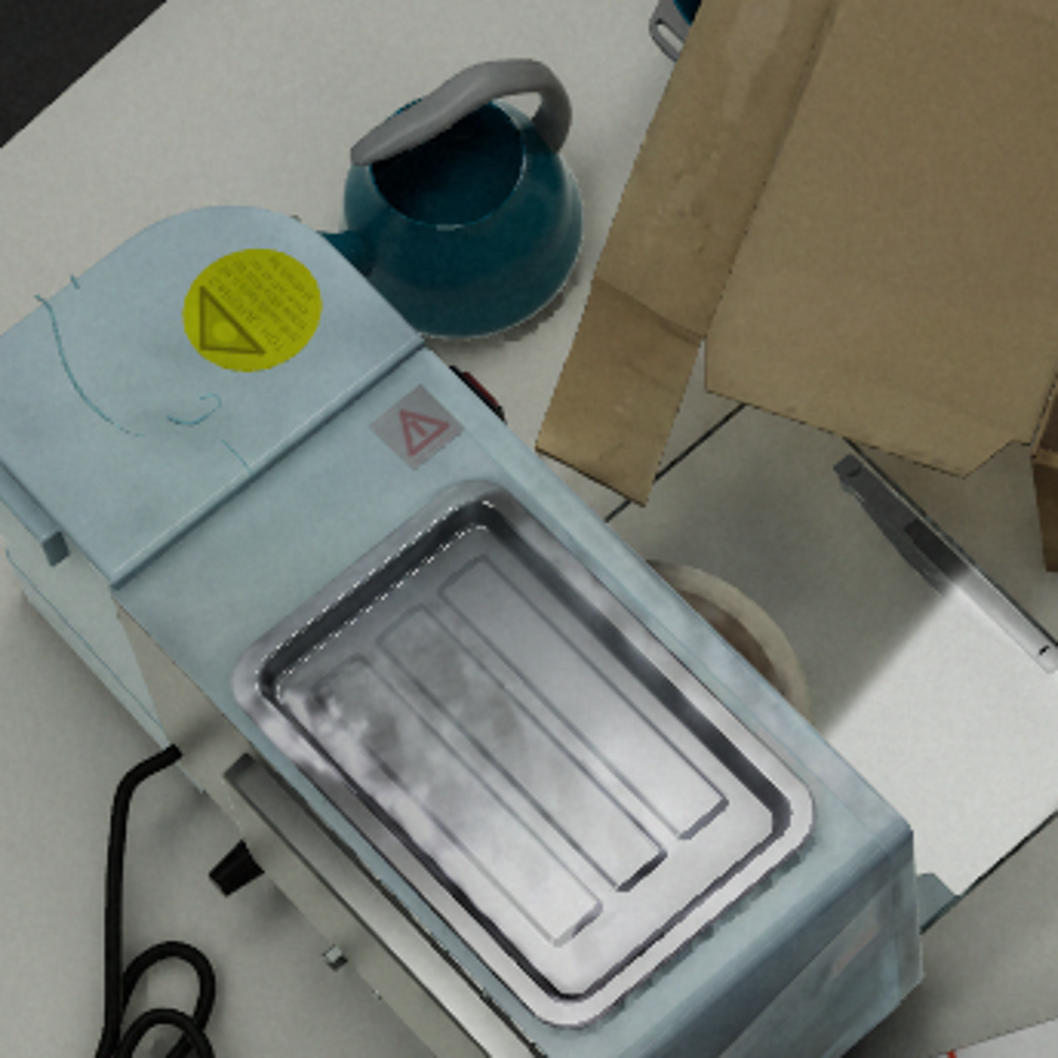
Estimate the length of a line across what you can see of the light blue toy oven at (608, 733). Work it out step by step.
Actual span ~ 48.0 cm
Edges: (101, 261), (899, 1005)
Span in the image = sqrt((899 - 101)**2 + (1005 - 261)**2) = 1091 px
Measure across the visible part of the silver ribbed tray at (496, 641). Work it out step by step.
Actual span ~ 14.9 cm
Edges: (395, 869), (648, 629)
Span in the image = sqrt((648 - 395)**2 + (869 - 629)**2) = 349 px
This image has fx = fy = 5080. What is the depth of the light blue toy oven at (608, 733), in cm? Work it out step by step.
Distance = focal length * actual span / span in the image = 5080 * 48.0 / 1091 = 223.5 cm
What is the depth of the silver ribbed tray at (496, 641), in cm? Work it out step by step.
Distance = focal length * actual span / span in the image = 5080 * 14.9 / 349 = 216.9 cm
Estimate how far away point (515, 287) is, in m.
2.44
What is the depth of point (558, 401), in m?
2.24
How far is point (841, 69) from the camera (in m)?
2.38
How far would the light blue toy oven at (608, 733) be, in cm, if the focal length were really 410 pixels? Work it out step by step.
Distance = focal length * actual span / span in the image = 410 * 48.0 / 1091 = 18.0 cm
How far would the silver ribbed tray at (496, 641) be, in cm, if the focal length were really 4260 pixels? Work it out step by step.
Distance = focal length * actual span / span in the image = 4260 * 14.9 / 349 = 181.9 cm
